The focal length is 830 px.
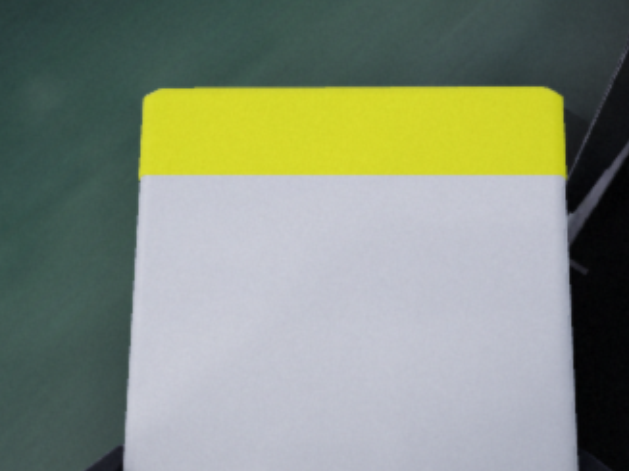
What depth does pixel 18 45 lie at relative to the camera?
18.1 cm

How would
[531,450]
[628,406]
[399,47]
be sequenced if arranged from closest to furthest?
[531,450], [628,406], [399,47]

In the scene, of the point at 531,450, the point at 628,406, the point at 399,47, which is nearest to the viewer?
the point at 531,450

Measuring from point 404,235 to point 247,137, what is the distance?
0.080 feet

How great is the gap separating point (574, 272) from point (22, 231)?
10.8cm

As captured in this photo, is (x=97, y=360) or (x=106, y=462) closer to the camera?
(x=106, y=462)

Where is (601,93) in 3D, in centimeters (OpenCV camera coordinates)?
(5.9, -2.9, 17.0)

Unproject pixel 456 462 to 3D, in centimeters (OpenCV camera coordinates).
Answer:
(1.7, 2.7, 10.0)

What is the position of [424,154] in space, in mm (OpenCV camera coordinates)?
(14, -10, 108)

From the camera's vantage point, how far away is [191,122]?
111 millimetres

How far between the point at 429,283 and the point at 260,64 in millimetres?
87

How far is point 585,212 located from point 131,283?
0.088 meters

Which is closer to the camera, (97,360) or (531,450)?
(531,450)

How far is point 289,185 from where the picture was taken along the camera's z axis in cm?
10.9

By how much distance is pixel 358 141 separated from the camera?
10.9cm

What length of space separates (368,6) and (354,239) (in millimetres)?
86

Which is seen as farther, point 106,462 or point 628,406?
point 628,406

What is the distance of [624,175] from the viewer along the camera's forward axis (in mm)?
156

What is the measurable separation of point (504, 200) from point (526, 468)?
33 mm

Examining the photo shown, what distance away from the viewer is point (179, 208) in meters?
0.109

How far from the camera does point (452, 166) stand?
0.108 metres

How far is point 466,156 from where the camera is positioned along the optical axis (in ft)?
0.354

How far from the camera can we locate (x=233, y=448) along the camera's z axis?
102 millimetres
